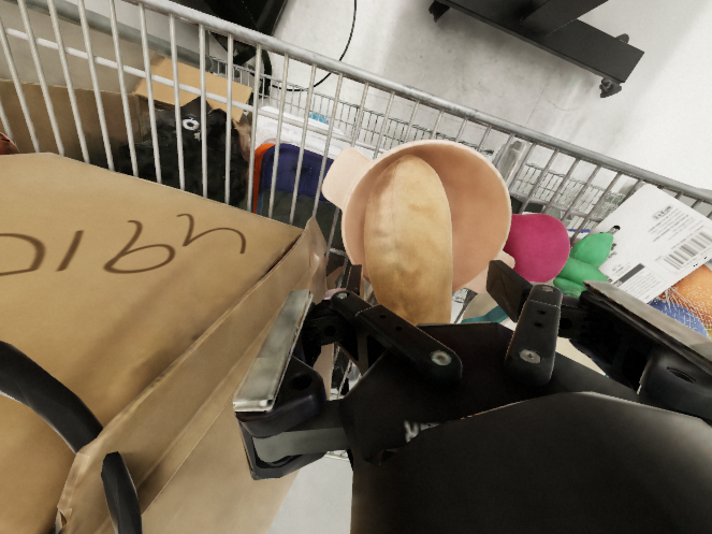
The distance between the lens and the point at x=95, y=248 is 14 cm.
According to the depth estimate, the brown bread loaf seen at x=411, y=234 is 16 cm from the camera.
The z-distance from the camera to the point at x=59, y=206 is 17 cm.
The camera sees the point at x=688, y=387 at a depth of 6 cm.
